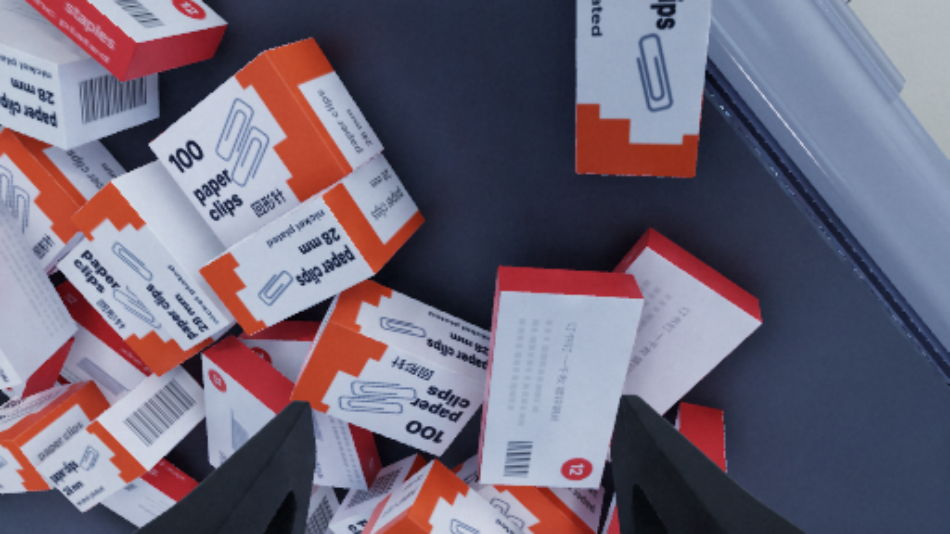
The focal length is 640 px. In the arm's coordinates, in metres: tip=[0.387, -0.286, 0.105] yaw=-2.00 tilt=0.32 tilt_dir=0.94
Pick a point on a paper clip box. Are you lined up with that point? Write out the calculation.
Paper clip box: at (132, 449)
Spot straight below the gripper: (555, 234)
Offset right in the image ≈ -0.126 m
Offset up in the image ≈ -0.080 m
Image right, in the arm's axes = (cos(yaw), sin(yaw)) = (cos(-2.00), sin(-2.00)) = (-0.416, -0.909)
Image up, in the arm's axes = (-sin(yaw), cos(yaw)) = (0.909, -0.416)
Move = offset right × image right + offset up × image up = -0.126 × (-0.416, -0.909) + (-0.080) × (0.909, -0.416) = (-0.020, 0.148) m
Target = tip + move = (0.387, -0.286) + (-0.020, 0.148) = (0.367, -0.138) m
Length of the move = √((-0.020)² + 0.148²) = 0.149 m
Lined up (within 0.02 m)? 0.149 ≥ 0.02, so no
